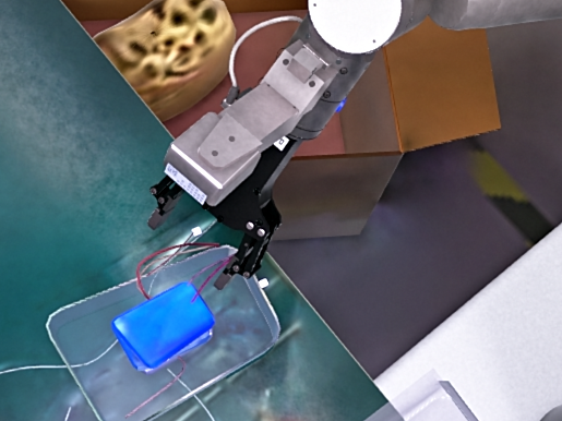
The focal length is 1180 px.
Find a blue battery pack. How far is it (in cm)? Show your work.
Position in the image: (160, 317)
Edge pixels: (128, 347), (202, 298)
Apparent span = √((202 − 128)² + (347 − 298)²) = 89 px
True span ≈ 7.4 cm
Depth = focal length × true span ÷ apparent span = 1180 × 7.4 ÷ 89 = 98.1 cm
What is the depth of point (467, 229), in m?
1.867
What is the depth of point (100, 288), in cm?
105.4
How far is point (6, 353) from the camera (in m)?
1.031
